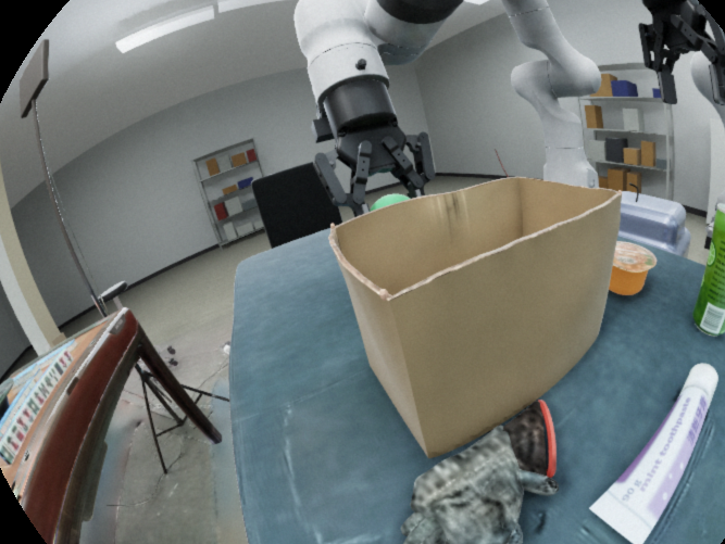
(1) Estimate depth: point [539, 37]. Give it in centimeters. Leave out the unit.
Solution: 43.2
(2) how far is the brown cardboard box near [439, 319] from the orange jelly cup near [624, 280] in real life
Give it in centimeters. Leave out the unit.
Solution: 31.4
(3) Give me the depth of point [607, 383]. Give it in centimeters. Leave out the unit.
Solution: 18.4
(4) Judge whether point [592, 276] lies more than 40 centimeters away from the camera. Write 1 for yes and 0 for no.
Solution: 0
